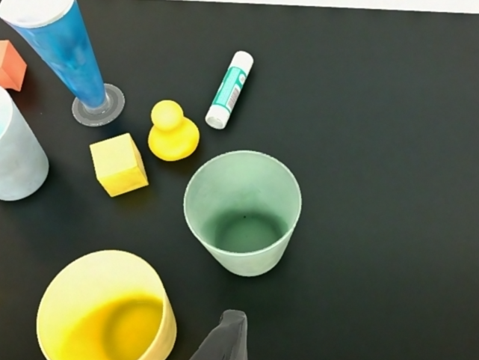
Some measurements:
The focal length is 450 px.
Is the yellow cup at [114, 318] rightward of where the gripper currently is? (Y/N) N
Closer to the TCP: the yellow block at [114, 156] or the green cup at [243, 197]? Should be the green cup.
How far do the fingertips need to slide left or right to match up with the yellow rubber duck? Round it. 14 centimeters left, more or less.
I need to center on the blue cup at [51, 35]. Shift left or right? For the blue cup at [51, 35], it's left.
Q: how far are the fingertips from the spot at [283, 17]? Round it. roughly 43 centimeters
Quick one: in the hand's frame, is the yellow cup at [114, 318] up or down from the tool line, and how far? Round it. It's 12 centimeters down in the gripper's frame.
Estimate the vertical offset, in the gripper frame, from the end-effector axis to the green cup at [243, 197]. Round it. It's 3 centimeters down in the gripper's frame.
